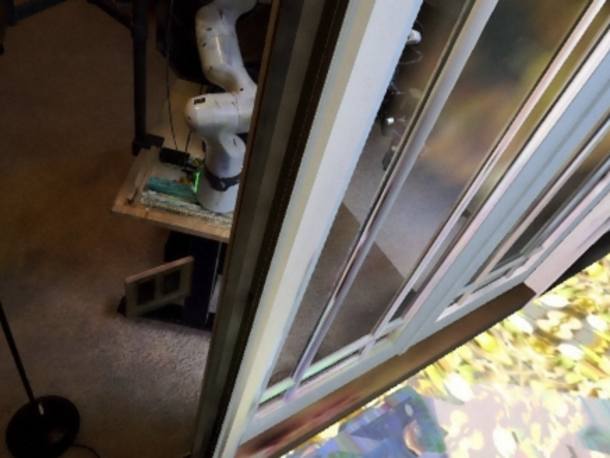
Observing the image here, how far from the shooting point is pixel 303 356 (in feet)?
5.21

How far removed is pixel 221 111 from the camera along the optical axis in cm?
131.3

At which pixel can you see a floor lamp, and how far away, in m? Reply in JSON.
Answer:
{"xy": [57, 426], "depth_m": 1.776}

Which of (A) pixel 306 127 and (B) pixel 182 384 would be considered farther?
(B) pixel 182 384

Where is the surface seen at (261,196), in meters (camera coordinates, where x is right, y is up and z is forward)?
(-0.071, 0.055, 0.845)

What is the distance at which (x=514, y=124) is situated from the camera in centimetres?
114.2

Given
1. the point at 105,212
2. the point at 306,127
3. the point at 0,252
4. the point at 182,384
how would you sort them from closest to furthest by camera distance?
1. the point at 306,127
2. the point at 182,384
3. the point at 0,252
4. the point at 105,212

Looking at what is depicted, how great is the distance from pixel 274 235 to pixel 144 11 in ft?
2.91

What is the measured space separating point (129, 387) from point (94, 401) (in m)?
0.13

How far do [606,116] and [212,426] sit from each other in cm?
155.2

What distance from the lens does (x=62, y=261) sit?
7.303 feet

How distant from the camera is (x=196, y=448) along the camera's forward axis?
6.014 ft

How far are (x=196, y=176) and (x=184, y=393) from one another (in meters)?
0.89

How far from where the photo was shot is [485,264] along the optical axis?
2076mm

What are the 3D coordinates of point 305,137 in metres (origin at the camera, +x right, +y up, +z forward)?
(0.000, 0.132, 0.733)

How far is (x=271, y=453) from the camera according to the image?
1887mm

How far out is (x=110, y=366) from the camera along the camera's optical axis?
1.99 meters

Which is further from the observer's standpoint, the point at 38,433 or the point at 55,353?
the point at 55,353
